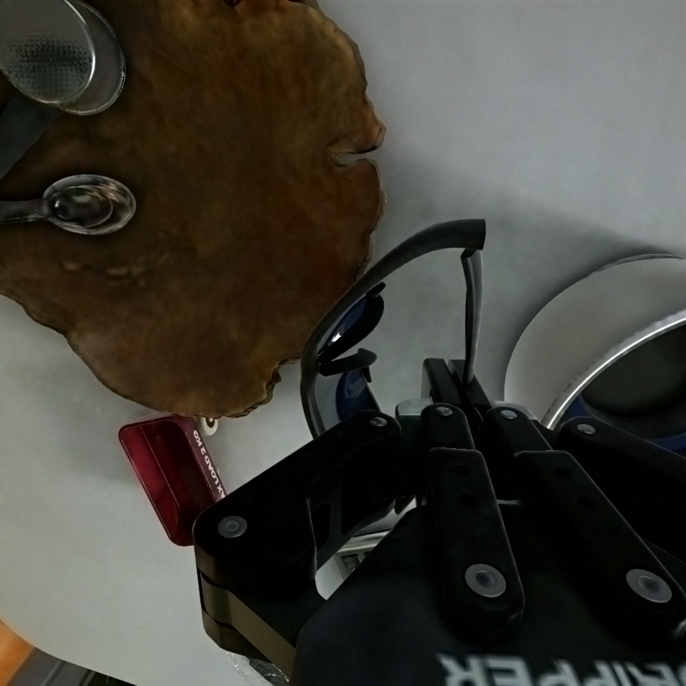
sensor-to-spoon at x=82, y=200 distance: 275 mm.
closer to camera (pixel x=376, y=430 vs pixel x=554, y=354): Pixel x=376, y=430.
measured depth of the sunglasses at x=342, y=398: 199 mm.
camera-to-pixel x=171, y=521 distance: 337 mm.
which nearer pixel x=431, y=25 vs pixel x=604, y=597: Pixel x=604, y=597.
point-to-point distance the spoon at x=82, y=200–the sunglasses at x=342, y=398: 200 mm.
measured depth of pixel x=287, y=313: 268 mm.
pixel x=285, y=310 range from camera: 269 mm.
